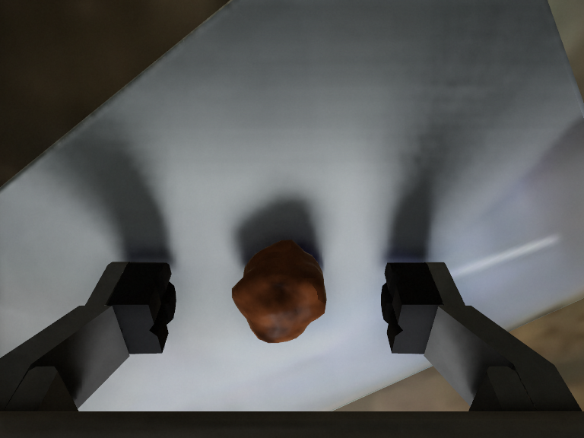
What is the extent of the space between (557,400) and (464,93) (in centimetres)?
6.7

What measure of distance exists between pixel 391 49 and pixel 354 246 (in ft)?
0.17

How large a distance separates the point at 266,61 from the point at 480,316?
0.243 ft

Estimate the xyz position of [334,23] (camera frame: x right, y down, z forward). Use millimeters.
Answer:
(9, -43, 90)

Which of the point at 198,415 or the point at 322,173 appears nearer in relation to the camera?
the point at 198,415

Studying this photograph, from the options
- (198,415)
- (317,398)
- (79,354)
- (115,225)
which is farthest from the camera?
(317,398)

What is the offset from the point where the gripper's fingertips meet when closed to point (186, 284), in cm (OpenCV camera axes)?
(-2.7, 0.3, 0.7)

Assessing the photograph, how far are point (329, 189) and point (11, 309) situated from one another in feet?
0.34

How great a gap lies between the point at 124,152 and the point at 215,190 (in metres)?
0.02

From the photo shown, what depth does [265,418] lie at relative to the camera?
63 millimetres

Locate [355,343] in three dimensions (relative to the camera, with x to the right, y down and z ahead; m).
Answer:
(0.020, 0.040, 0.133)

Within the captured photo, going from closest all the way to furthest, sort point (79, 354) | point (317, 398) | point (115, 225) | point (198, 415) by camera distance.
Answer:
point (198, 415) < point (79, 354) < point (115, 225) < point (317, 398)

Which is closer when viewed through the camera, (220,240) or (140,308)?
(140,308)

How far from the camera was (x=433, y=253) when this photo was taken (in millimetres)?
117

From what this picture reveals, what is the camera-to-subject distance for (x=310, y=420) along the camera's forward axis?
0.207ft

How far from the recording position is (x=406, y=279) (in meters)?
0.10

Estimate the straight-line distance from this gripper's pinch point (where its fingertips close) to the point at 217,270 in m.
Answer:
0.02

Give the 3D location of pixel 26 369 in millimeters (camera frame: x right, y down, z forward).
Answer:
(-51, 29, 79)

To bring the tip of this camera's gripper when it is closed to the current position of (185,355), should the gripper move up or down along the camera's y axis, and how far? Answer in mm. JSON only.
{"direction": "down", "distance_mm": 29}

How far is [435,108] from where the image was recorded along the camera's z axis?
9.9cm

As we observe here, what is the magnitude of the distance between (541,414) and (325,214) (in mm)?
64

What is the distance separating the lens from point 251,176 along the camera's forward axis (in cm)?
10.7

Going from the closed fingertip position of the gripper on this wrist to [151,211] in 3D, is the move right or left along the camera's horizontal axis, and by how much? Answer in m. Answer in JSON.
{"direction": "left", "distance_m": 0.034}

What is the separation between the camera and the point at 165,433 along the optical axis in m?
0.06

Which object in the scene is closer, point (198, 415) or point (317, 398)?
point (198, 415)

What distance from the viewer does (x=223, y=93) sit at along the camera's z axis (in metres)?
0.10

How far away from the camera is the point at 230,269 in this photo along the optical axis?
0.393 ft
